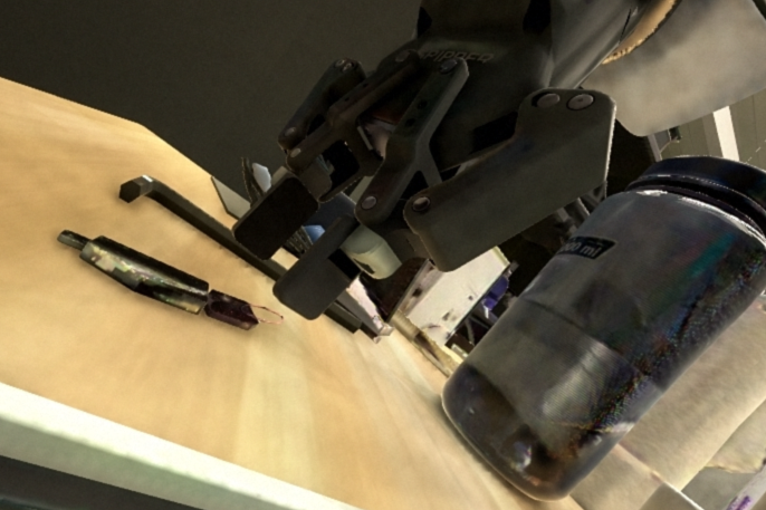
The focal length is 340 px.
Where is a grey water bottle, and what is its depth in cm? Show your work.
Pixel: (535, 383)
Edges: (481, 456), (726, 200)
Size in pixels = sqrt((726 - 481)**2 + (456 - 200)**2) = 354 px
Real size ~ 18.5 cm
Distance from the camera = focal length * real size / size in pixels = 340 * 18.5 / 354 = 17.8 cm
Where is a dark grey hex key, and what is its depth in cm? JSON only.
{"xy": [152, 192], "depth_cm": 18.9}
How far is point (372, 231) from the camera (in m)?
0.108
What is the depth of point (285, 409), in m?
0.106
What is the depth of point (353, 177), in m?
0.158
